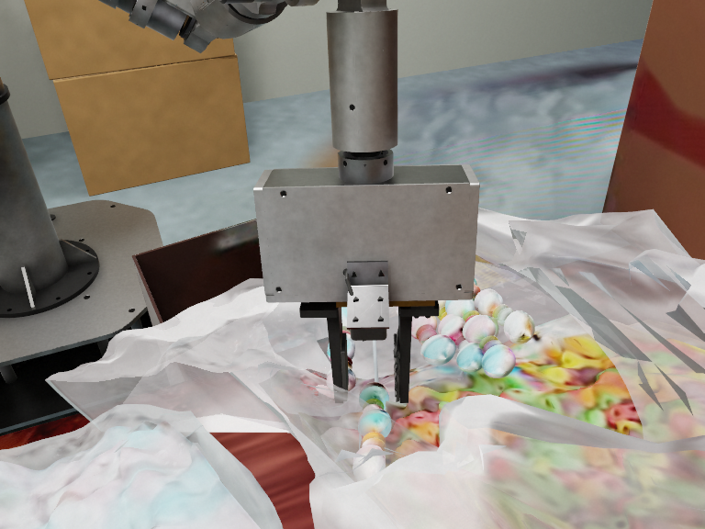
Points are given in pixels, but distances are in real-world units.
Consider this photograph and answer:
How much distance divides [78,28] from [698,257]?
1.84 meters

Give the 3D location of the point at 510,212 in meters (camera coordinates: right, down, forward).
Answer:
(0.538, -0.176, 2.009)

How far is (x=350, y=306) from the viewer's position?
38.6 cm

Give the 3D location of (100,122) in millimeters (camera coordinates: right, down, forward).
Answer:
(-850, -479, 1996)

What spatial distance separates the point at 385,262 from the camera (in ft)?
1.28

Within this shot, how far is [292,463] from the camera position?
510 millimetres

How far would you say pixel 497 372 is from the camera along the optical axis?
0.48m

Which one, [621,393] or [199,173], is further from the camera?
[199,173]

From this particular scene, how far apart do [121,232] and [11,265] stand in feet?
0.89

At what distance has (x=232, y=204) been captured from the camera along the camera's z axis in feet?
6.79

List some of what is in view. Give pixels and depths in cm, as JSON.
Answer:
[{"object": "candy skewer", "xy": [494, 351], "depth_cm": 48.9}]

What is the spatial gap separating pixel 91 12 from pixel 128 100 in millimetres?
289

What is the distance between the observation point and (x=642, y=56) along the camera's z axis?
66.2 centimetres

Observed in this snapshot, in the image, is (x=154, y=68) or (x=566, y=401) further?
(x=154, y=68)

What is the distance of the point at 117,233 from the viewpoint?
4.458 feet

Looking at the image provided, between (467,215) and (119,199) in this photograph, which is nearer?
(467,215)

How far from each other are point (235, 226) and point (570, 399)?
0.74 metres

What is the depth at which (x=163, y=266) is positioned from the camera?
41.49 inches
